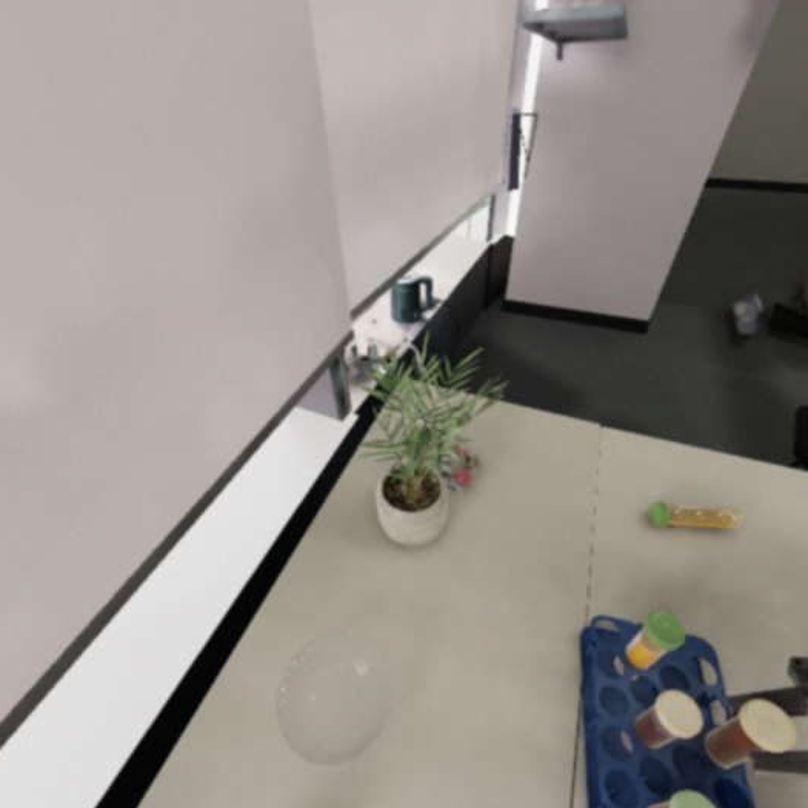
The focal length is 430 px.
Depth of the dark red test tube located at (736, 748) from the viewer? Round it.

37 cm from the camera.

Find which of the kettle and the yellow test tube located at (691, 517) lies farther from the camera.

Farther: the kettle

